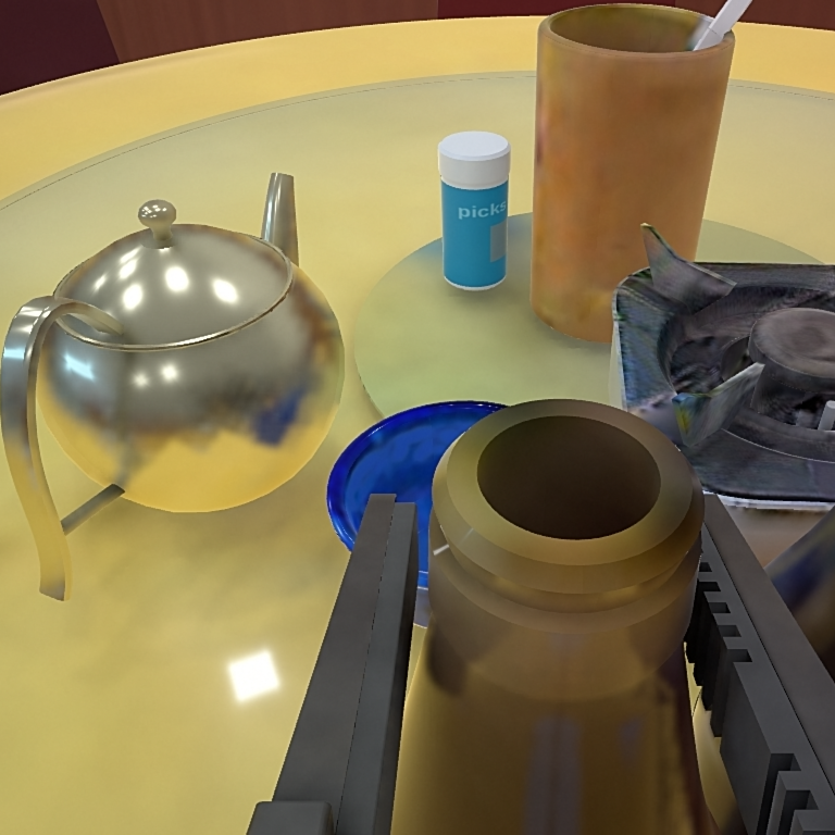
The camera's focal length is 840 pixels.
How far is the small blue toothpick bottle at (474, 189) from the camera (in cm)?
50.7
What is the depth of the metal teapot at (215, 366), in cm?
32.4
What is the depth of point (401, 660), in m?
0.09
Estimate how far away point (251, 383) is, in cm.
32.8
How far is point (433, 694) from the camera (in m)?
0.10
